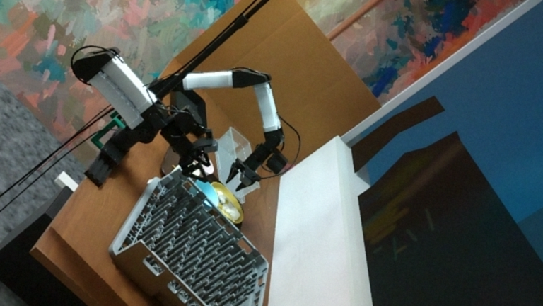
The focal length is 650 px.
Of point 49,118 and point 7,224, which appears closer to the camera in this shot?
point 7,224

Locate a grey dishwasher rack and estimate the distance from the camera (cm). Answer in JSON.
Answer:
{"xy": [230, 270], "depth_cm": 217.1}

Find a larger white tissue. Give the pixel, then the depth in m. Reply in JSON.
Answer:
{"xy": [233, 215], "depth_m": 2.468}

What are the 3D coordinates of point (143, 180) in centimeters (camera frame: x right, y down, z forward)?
(-41.9, 9.2, 211.6)

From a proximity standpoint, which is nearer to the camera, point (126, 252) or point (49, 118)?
point (126, 252)

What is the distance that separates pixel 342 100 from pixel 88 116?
4.126 ft

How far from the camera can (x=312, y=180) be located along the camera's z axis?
9.524 feet

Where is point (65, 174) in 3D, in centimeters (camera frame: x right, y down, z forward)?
(-98.4, 10.3, 307.9)

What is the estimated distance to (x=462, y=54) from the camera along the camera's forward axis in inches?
115.06

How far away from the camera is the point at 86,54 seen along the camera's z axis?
1.947 metres

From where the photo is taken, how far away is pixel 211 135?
2.024 metres

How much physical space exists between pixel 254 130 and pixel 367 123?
0.544 meters

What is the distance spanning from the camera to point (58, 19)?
119.27 inches

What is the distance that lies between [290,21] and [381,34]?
415 mm

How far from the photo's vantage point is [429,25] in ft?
9.510

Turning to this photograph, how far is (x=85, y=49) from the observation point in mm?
3074

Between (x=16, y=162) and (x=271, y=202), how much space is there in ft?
3.792

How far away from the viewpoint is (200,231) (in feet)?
6.904

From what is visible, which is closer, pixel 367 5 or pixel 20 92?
pixel 367 5
